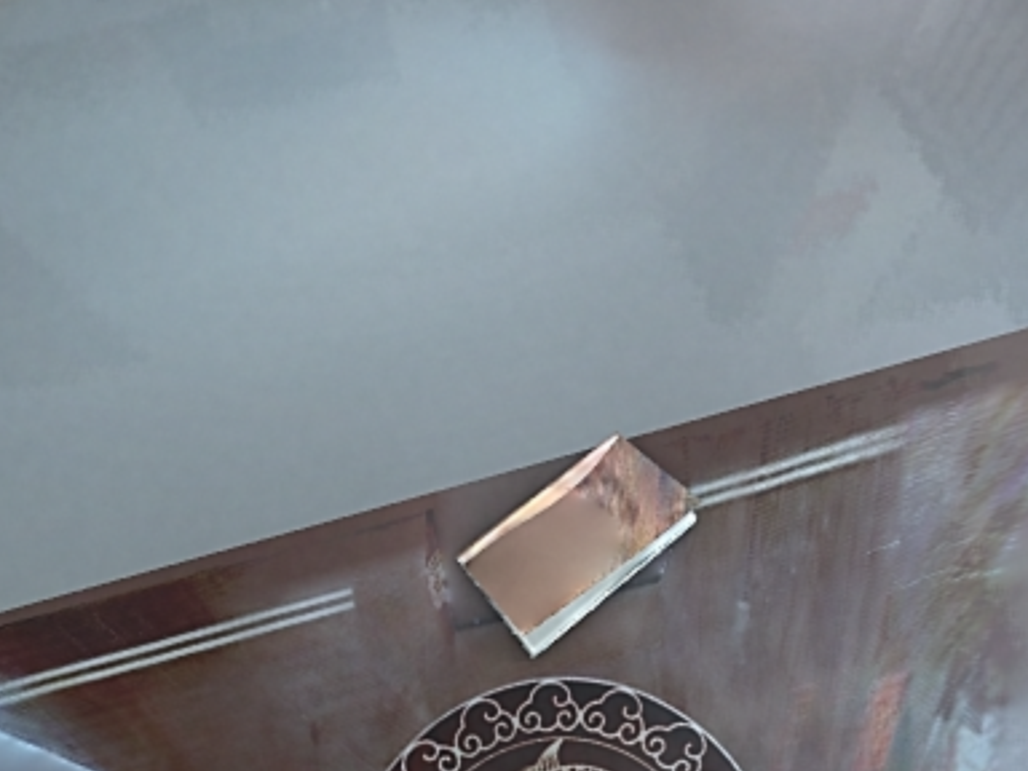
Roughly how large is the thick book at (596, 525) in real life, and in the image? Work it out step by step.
Physical size ≈ 21.6 cm
Edges: (494, 607), (664, 471)
Size in the image = √((664 − 494)² + (607 − 471)²) = 218 px
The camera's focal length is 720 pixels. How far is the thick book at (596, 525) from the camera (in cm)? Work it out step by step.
Distance = focal length × physical size / size in the image = 720 × 21.6 / 218 = 71.3 cm
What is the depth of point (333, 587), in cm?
75.3
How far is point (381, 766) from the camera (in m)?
0.68
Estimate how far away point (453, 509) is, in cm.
77.7
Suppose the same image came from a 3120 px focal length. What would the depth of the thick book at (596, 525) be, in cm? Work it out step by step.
Distance = focal length × physical size / size in the image = 3120 × 21.6 / 218 = 309.1 cm
